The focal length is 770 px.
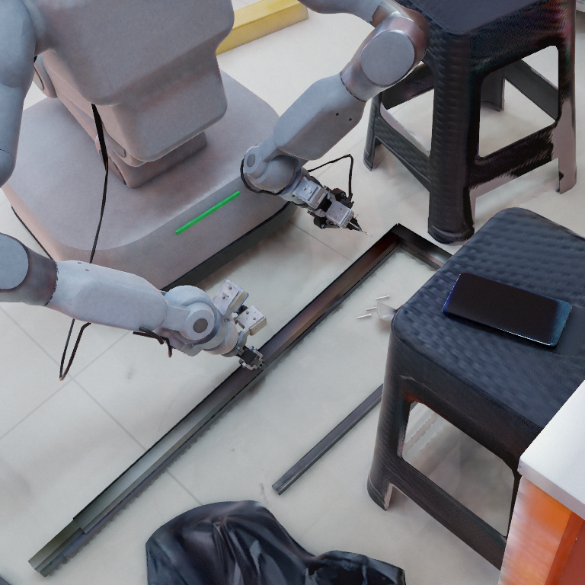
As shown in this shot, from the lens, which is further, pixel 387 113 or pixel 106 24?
pixel 387 113

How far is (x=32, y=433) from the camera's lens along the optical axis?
155.3 cm

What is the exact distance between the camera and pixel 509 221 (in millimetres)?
1061

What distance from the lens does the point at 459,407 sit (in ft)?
3.16

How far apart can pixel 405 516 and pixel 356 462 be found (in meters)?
0.13

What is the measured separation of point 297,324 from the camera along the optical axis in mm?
1565

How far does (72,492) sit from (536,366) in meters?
0.94

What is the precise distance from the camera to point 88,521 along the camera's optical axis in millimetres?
1364

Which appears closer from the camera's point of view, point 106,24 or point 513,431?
point 513,431

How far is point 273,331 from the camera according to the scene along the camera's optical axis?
162.3 centimetres

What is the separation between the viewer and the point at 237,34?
2255 mm

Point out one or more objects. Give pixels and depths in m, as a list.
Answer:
- black metal bar (372,401): 1.470 m
- black phone (490,297): 0.974 m
- black plastic stool (471,37): 1.361 m

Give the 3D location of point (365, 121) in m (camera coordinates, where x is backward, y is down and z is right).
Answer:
(-1.996, -0.446, 0.190)

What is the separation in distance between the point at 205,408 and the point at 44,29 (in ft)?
2.40

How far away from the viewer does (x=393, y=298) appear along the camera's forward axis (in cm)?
163.2

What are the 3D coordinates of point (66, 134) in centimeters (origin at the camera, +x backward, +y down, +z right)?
(-170.6, -35.2, -50.4)

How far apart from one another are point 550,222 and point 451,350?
252mm

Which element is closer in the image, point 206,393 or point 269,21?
point 206,393
